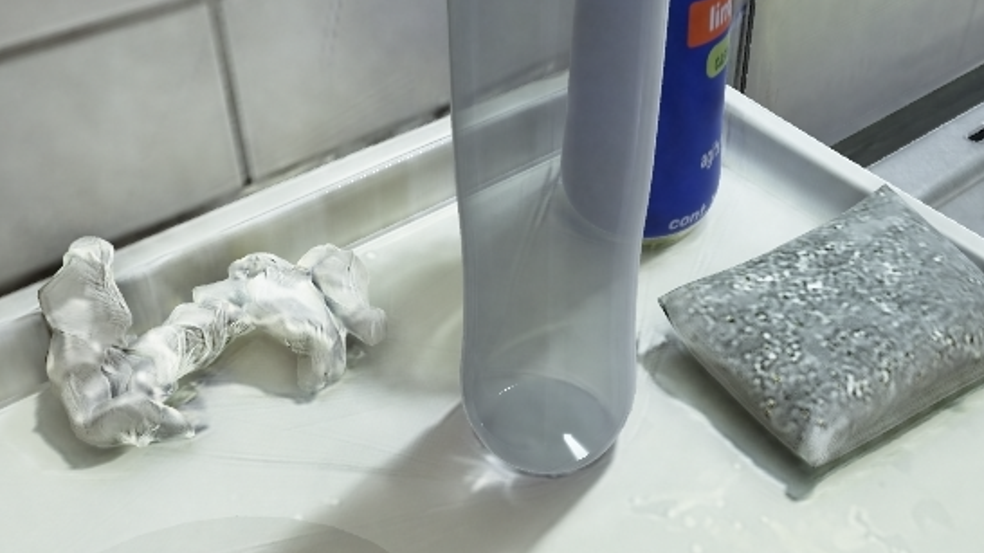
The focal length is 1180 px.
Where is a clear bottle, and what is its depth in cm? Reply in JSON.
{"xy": [579, 98], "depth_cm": 29.5}
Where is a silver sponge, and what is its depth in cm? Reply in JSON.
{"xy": [873, 276], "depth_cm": 43.3}
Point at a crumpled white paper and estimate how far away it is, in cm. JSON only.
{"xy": [83, 294], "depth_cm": 39.0}
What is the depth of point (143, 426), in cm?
39.1
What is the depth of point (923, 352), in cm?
41.3
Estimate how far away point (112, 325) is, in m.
0.39
